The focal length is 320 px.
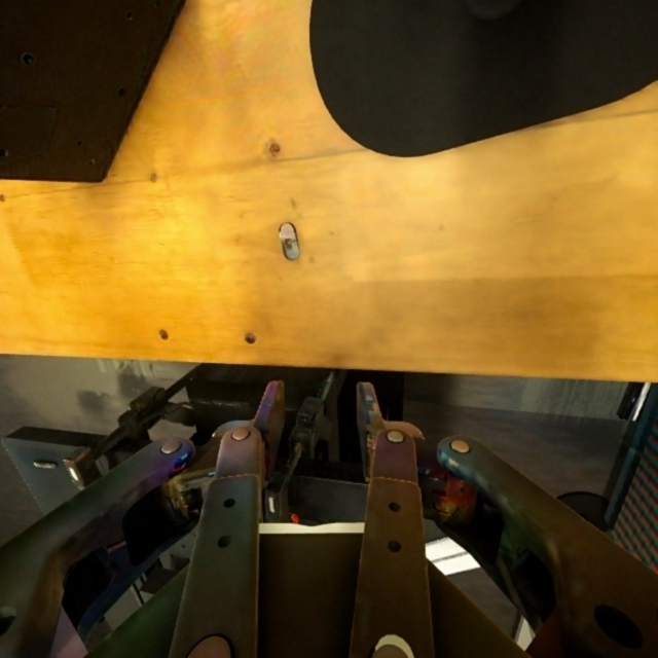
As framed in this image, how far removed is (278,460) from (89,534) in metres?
0.294

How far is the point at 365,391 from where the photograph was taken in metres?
0.131

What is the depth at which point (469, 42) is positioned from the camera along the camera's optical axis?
15.0 centimetres

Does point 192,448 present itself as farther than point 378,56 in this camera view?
No

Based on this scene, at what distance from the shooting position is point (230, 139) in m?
0.196

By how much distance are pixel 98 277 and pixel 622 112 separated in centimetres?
35.1

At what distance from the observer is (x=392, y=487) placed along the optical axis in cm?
7.3

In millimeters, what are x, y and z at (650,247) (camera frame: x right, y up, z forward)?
(167, 43, 166)

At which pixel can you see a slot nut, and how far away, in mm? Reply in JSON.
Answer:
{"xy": [290, 229], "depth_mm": 205}

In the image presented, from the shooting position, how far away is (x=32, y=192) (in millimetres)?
246

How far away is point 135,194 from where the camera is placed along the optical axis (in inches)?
8.88

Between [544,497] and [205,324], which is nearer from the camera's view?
[544,497]

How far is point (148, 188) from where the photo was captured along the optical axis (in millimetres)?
221

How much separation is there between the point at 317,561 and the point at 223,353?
0.708 feet

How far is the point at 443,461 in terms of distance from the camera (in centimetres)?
9.0

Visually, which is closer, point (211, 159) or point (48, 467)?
point (211, 159)

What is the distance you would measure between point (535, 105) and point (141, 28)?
0.669ft

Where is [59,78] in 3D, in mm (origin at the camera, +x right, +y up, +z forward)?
(-132, 122, 155)
